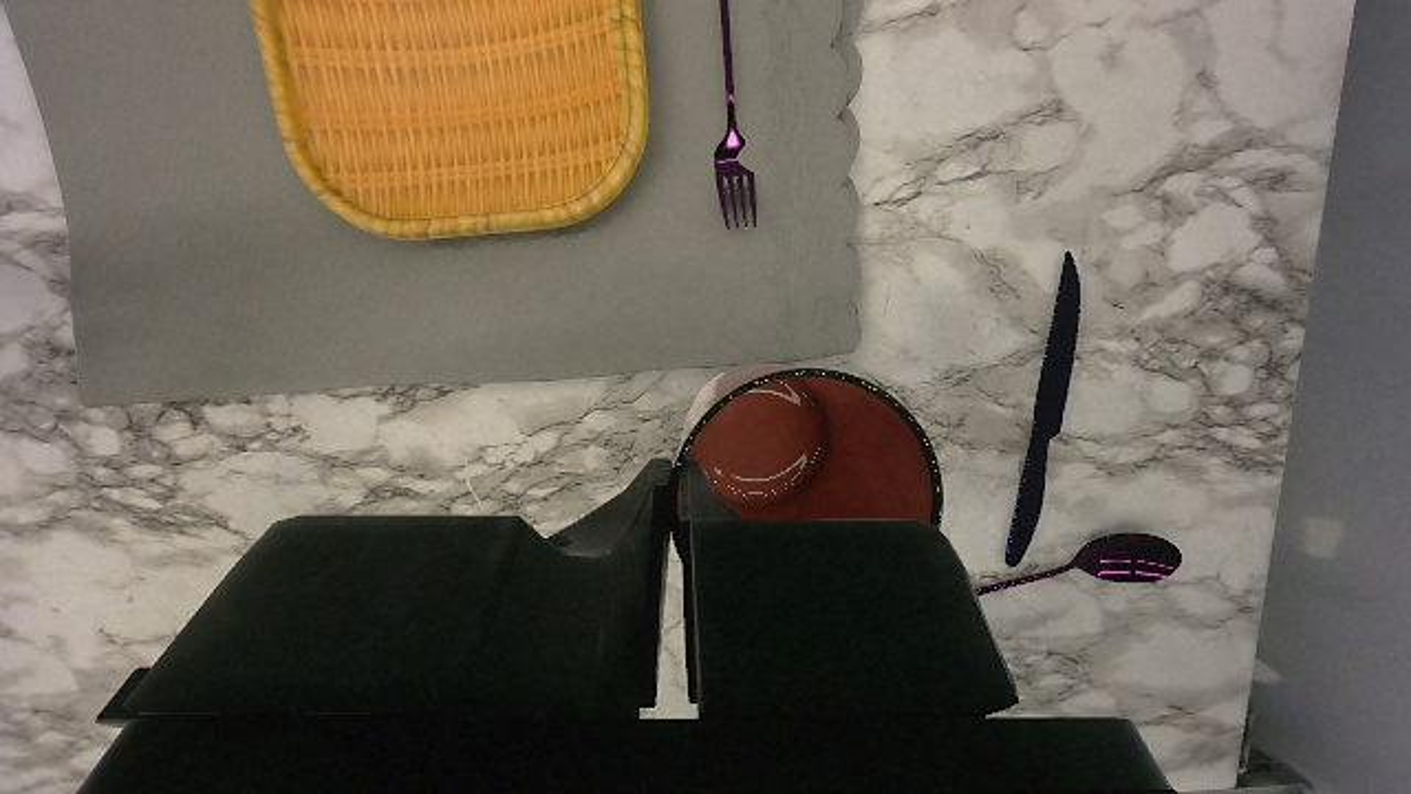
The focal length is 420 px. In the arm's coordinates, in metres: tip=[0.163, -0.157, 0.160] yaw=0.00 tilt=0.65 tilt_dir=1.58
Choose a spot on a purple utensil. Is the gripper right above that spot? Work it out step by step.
Purple utensil: pixel (1125, 550)
Spot straight below the gripper: (689, 390)
Gap right in the image ≈ 0.310 m
Gap up in the image ≈ -0.110 m
Image right, in the arm's axes = (cos(yaw), sin(yaw)) = (cos(0.00), sin(0.00)) = (1.000, 0.000)
Image up, in the arm's axes = (-sin(yaw), cos(yaw)) = (0.000, 1.000)
Move = gap right × image right + gap up × image up = 0.310 × (1.000, 0.000) + (-0.110) × (0.000, 1.000) = (0.310, -0.110) m
Goal = tip + move = (0.163, -0.157) + (0.310, -0.110) = (0.473, -0.267) m
Length of the move = √(0.310² + (-0.110)²) = 0.329 m
Lined up (within 0.02 m)? 0.329 ≥ 0.02, so no
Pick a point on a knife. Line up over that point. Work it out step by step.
Knife: pixel (1050, 420)
Spot straight below the gripper: (689, 390)
Gap right in the image ≈ 0.244 m
Gap up in the image ≈ -0.017 m
Image right, in the arm's axes = (cos(yaw), sin(yaw)) = (cos(0.00), sin(0.00)) = (1.000, 0.000)
Image up, in the arm's axes = (-sin(yaw), cos(yaw)) = (0.000, 1.000)
Move = gap right × image right + gap up × image up = 0.244 × (1.000, 0.000) + (-0.017) × (0.000, 1.000) = (0.244, -0.017) m
Goal = tip + move = (0.163, -0.157) + (0.244, -0.017) = (0.407, -0.174) m
Length of the move = √(0.244² + (-0.017)²) = 0.245 m
Lined up before the move (within 0.02 m)? 0.245 ≥ 0.02, so no
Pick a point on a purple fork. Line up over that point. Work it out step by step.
Purple fork: pixel (724, 168)
Spot straight below the gripper: (689, 390)
Gap right in the image ≈ 0.019 m
Gap up in the image ≈ 0.137 m
Image right, in the arm's axes = (cos(yaw), sin(yaw)) = (cos(0.00), sin(0.00)) = (1.000, 0.000)
Image up, in the arm's axes = (-sin(yaw), cos(yaw)) = (0.000, 1.000)
Move = gap right × image right + gap up × image up = 0.019 × (1.000, 0.000) + 0.137 × (0.000, 1.000) = (0.019, 0.137) m
Goal = tip + move = (0.163, -0.157) + (0.019, 0.137) = (0.182, -0.020) m
Length of the move = √(0.019² + 0.137²) = 0.138 m
Lined up before the move (within 0.02 m)? 0.138 ≥ 0.02, so no
